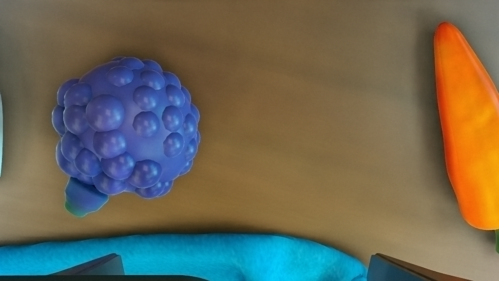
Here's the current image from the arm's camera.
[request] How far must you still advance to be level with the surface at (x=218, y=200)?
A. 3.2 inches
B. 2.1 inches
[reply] A
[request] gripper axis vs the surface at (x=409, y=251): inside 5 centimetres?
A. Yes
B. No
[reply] B
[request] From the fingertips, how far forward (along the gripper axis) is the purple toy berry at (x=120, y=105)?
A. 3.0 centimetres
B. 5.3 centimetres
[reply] B
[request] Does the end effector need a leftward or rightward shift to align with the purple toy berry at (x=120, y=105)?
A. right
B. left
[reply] B
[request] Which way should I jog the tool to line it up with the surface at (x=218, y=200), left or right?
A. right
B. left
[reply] B
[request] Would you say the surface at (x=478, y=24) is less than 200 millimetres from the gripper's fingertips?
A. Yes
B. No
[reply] A
